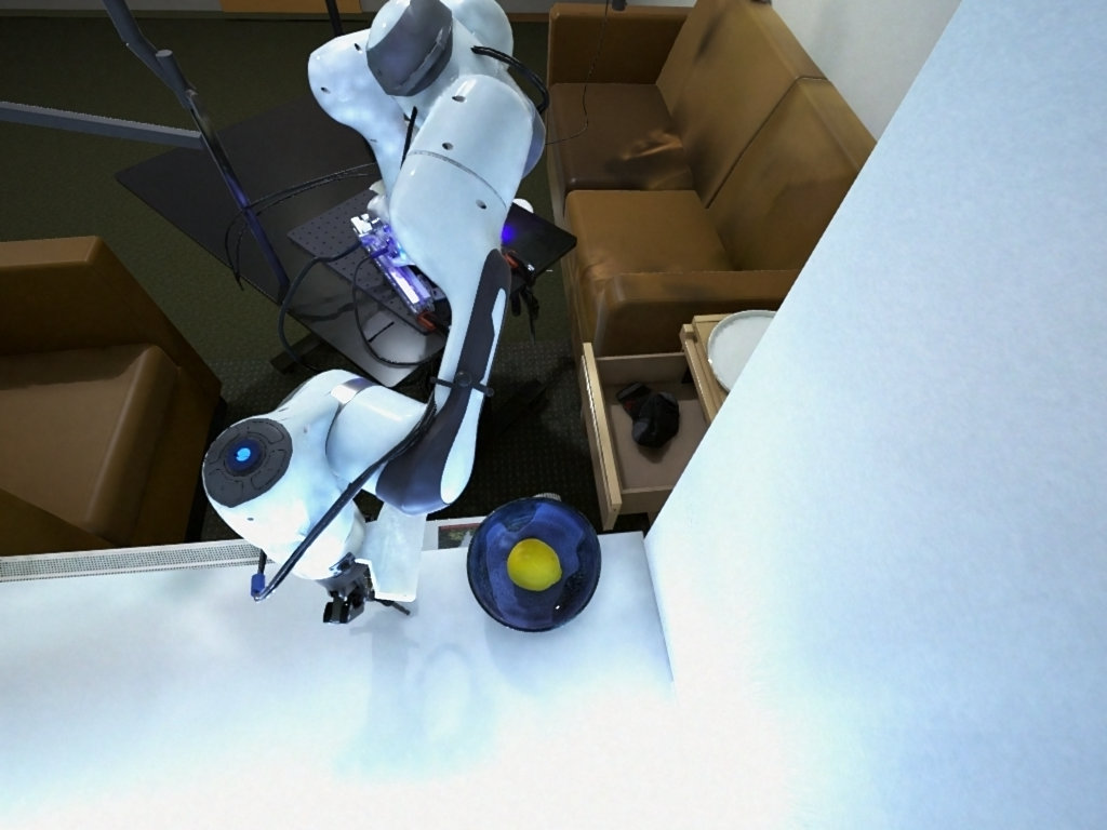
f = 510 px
So how far away from us is the lemon in this picture?
a: 0.47m b: 0.68m
b
is the lemon over 0.029m wide
a: Yes b: No
a
